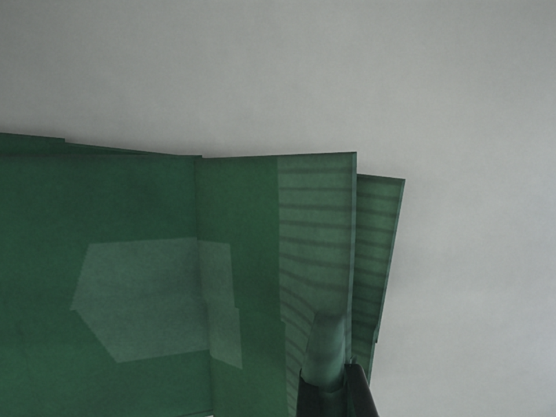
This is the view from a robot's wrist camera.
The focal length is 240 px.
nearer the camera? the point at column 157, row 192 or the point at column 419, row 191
the point at column 157, row 192
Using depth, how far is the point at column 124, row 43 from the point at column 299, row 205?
approximately 10.6 cm
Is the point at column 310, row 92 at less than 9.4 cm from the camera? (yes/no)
no
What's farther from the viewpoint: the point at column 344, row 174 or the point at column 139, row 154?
the point at column 139, row 154
